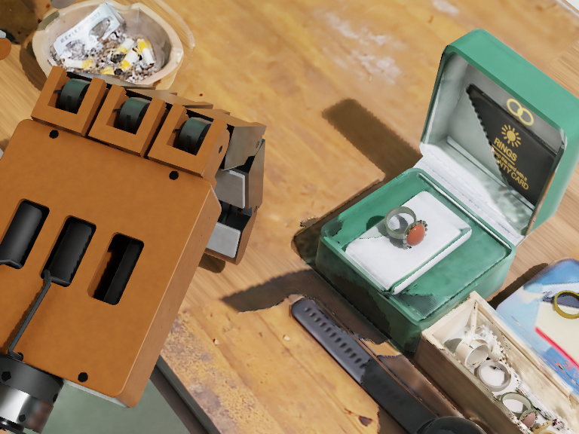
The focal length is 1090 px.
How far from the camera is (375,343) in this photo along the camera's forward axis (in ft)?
2.36

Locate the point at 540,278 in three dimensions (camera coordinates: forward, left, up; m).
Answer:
(0.737, -0.169, -0.041)

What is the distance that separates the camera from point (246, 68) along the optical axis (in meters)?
0.87

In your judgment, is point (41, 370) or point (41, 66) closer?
point (41, 370)

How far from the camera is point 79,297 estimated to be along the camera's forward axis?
22.16 inches

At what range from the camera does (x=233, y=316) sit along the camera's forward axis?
2.372 feet

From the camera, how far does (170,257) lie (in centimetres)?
56.5

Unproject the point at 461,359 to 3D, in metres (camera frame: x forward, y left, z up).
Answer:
(0.696, -0.110, -0.091)

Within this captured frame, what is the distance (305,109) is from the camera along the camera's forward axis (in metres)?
0.85

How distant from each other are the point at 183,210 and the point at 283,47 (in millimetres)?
353

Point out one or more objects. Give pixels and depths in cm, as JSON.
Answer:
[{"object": "crumpled rectangular sheet", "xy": [99, 19], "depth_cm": 85.4}, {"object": "black smartwatch", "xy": [334, 334], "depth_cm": 71.7}, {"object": "gold ring", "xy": [565, 291], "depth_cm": 72.7}, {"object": "black warranty card", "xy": [527, 176], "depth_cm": 73.2}, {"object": "cigarette butt", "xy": [124, 64], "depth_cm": 83.6}]

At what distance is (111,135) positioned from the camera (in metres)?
0.59

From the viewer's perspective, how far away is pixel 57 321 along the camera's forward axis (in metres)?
0.56

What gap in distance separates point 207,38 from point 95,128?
322 mm

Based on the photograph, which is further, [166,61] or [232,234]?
[166,61]

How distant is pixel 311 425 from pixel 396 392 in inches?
2.34

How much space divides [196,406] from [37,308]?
163mm

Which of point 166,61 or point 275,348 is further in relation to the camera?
point 166,61
